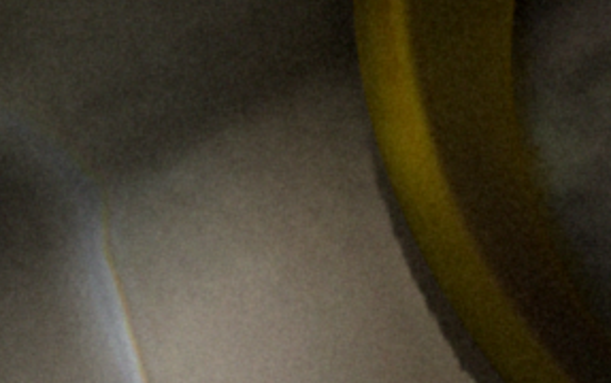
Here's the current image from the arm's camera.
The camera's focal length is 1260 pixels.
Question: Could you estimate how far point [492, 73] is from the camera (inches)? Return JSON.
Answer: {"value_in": 12.9}

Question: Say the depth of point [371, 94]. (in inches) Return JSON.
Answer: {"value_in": 10.9}

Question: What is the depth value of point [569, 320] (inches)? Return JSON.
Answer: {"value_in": 11.3}

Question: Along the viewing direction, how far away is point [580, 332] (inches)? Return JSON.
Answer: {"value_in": 11.3}

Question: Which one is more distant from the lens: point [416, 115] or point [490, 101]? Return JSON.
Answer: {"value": "point [490, 101]"}

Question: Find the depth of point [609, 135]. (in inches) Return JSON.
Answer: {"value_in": 12.8}

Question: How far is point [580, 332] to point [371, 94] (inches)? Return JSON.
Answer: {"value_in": 2.8}

